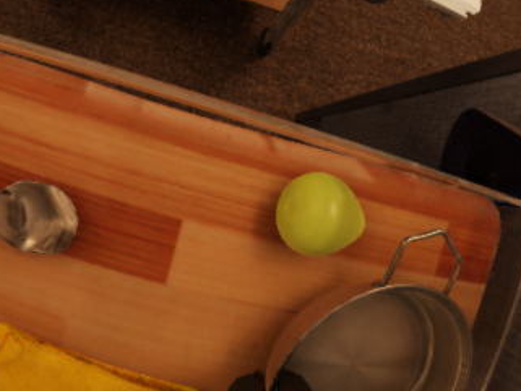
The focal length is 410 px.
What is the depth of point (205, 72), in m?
0.71
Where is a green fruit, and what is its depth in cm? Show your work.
Location: (314, 218)
Endpoints: (279, 233), (355, 195)
Span in the image = sqrt((355 - 279)^2 + (233 - 195)^2) = 85 px
Actual span ≈ 3.4 cm
Distance = focal length * actual span / span in the image = 410 * 3.4 / 85 = 16.4 cm
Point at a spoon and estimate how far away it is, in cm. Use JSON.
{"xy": [36, 216], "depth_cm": 15.8}
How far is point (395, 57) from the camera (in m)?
0.79
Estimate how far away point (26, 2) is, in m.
0.64
